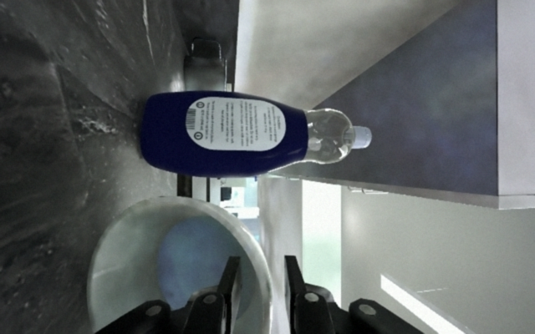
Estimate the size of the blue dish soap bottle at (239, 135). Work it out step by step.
Physical span ≈ 23.1 cm
Endpoints: (140, 131), (355, 140)
Apparent span = √((355 − 140)² + (140 − 131)²) = 215 px
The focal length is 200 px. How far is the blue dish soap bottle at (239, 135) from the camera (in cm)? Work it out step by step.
Depth = focal length × physical span ÷ apparent span = 200 × 23.1 ÷ 215 = 21.5 cm
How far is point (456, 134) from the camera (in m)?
0.338
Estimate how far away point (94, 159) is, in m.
0.136
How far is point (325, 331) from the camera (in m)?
0.063
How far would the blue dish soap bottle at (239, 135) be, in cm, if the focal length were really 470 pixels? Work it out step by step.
Depth = focal length × physical span ÷ apparent span = 470 × 23.1 ÷ 215 = 50.5 cm
